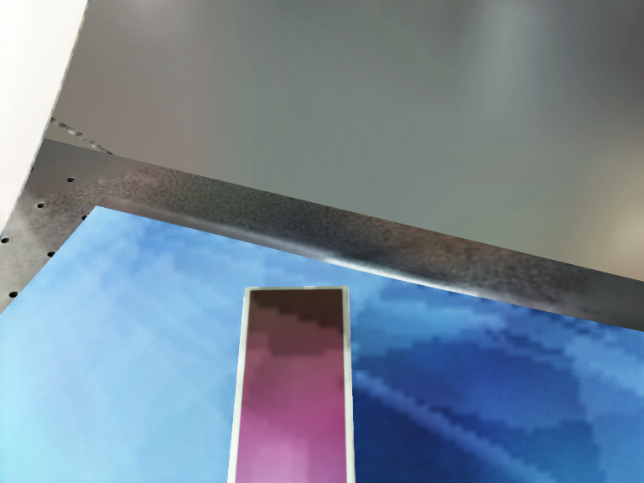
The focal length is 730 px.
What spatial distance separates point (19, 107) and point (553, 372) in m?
0.24

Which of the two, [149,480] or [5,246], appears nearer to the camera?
[149,480]

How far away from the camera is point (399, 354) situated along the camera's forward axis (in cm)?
32.0

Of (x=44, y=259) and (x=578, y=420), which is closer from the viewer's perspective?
(x=578, y=420)

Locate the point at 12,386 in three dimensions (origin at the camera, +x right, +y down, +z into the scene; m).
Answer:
(-0.133, 0.062, 0.314)

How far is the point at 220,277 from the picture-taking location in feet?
1.17

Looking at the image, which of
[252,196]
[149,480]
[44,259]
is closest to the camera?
[149,480]

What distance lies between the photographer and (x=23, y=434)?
11.68 inches

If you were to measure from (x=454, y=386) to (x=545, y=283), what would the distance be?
0.259 feet

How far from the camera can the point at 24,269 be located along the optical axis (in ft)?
1.21

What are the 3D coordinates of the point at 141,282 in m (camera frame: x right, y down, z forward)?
(-0.088, 0.020, 0.357)

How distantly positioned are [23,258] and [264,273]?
12.6 centimetres

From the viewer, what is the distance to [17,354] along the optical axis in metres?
0.33

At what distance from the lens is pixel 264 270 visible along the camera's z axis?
36.0 cm

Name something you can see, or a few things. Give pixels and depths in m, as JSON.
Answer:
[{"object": "purple box", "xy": [289, 372], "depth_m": 0.239}]

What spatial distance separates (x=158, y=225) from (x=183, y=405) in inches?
4.54

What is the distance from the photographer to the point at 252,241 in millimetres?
379

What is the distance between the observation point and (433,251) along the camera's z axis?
0.37 metres
